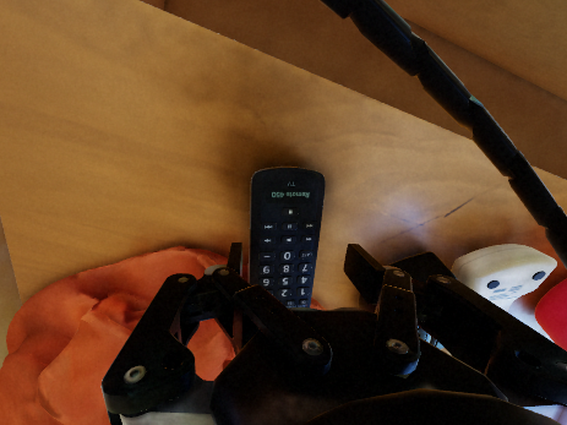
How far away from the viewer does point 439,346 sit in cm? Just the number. 23.6
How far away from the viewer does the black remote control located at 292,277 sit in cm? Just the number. 17.9
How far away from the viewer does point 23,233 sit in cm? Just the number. 15.7
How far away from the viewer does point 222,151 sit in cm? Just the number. 15.9
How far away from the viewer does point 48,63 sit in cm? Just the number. 12.1
